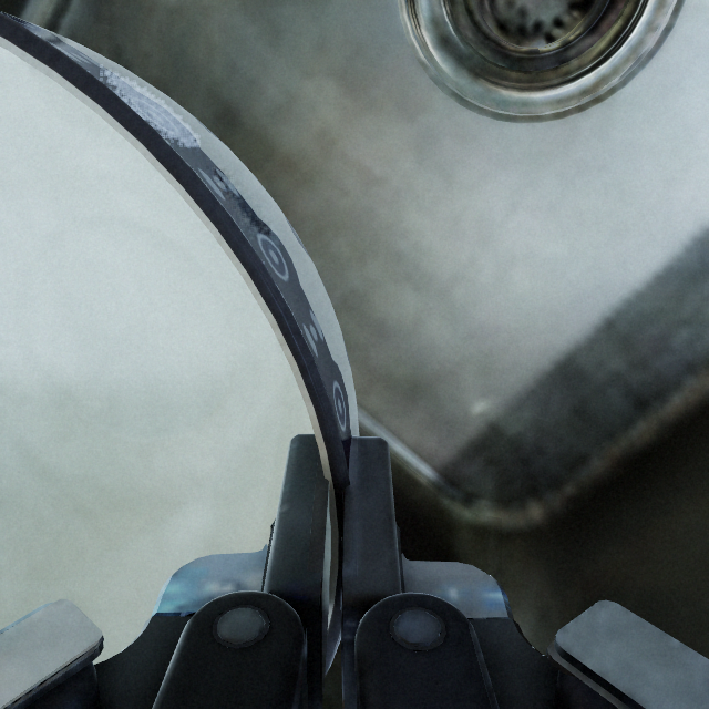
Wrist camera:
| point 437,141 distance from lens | 30.8 cm. |
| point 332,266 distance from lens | 33.9 cm. |
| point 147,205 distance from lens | 15.5 cm. |
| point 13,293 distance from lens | 17.5 cm. |
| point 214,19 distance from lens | 30.9 cm. |
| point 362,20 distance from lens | 29.7 cm. |
